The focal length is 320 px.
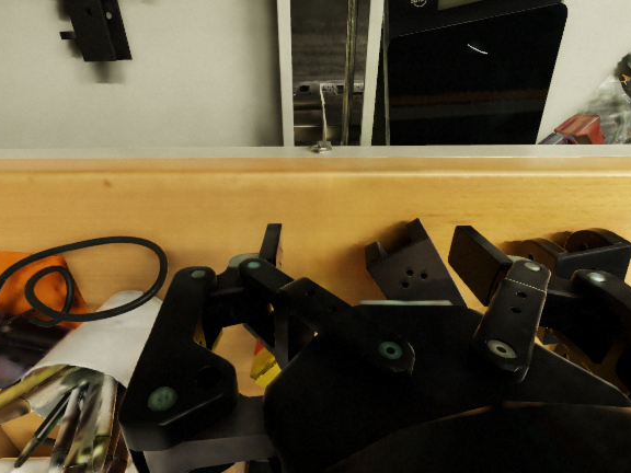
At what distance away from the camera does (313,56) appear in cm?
100.3

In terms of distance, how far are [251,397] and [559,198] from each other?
0.26 meters

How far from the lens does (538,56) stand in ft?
0.94

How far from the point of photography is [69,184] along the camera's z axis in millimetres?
225

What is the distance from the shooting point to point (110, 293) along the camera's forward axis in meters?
0.28

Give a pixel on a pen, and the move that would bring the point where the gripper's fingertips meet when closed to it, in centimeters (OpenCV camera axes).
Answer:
[35, 399], offset (-18.9, 9.8, 0.7)

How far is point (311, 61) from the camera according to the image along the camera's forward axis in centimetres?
101.0

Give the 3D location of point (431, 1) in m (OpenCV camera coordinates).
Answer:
(0.092, -0.190, 0.263)

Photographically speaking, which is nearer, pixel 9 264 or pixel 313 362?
pixel 313 362

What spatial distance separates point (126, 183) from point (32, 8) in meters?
0.24

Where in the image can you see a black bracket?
[91, 22]

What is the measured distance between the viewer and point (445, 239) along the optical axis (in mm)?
251

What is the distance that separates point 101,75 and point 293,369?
0.39 m

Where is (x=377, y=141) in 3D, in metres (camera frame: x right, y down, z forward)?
(0.067, -0.106, 0.359)

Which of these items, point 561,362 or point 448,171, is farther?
point 448,171

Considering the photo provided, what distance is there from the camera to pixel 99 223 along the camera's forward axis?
24.1 cm

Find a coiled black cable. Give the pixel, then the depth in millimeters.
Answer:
(111,240), 241 millimeters

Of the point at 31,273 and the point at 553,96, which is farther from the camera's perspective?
the point at 553,96

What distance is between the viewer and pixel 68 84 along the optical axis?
0.33m

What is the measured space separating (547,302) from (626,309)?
2.0 centimetres
